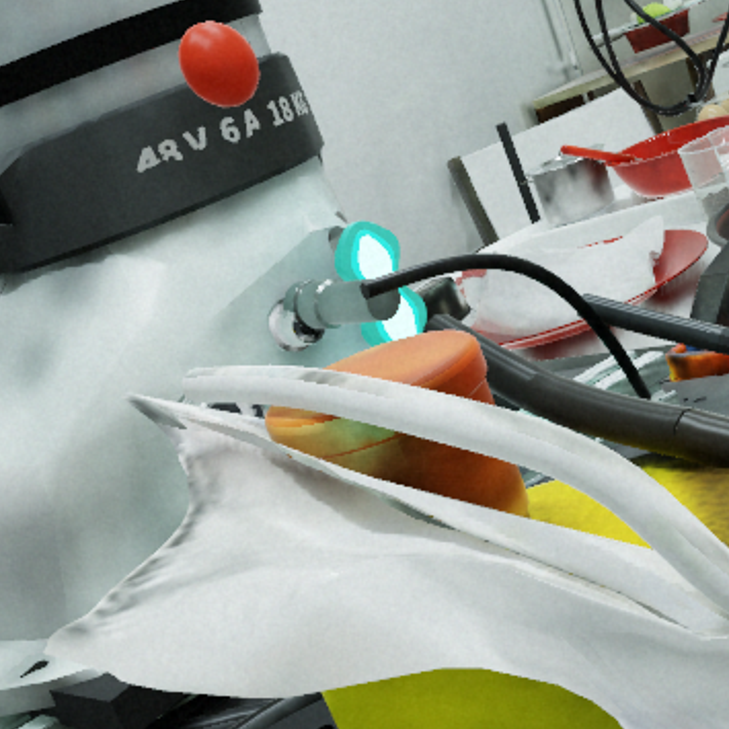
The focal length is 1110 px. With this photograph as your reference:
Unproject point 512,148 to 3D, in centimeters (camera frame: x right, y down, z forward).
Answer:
(24.2, -35.0, 182.4)

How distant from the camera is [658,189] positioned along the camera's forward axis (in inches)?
48.88

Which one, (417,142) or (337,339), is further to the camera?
(417,142)

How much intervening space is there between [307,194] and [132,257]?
0.211 feet

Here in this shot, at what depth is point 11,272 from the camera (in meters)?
0.36

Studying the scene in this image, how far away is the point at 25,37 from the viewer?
34.9 centimetres

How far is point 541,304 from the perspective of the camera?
2.989ft

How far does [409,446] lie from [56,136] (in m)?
0.22

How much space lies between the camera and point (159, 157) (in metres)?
0.35

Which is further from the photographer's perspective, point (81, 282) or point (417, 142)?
point (417, 142)

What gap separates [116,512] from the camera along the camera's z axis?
1.071 feet

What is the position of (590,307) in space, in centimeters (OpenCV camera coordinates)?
(5.6, -1.4, 27.3)

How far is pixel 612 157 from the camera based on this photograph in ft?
4.19

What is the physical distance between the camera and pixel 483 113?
2388mm

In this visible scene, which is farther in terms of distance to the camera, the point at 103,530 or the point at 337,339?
the point at 337,339

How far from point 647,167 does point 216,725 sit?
103.5 cm

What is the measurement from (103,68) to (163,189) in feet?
0.13
